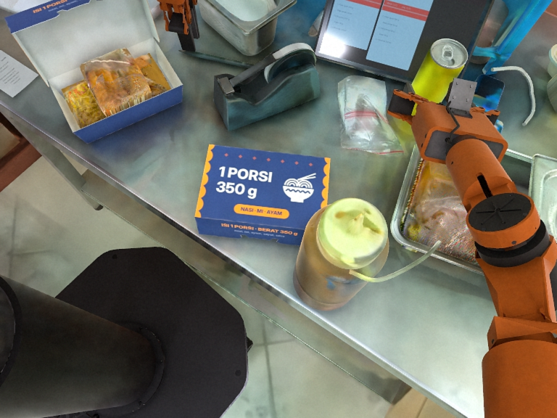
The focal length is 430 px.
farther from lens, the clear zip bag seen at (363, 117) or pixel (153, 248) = pixel (153, 248)
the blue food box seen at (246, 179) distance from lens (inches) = 22.9
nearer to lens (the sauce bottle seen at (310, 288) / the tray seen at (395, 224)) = sauce bottle
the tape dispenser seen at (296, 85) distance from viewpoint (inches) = 25.4
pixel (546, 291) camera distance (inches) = 11.8
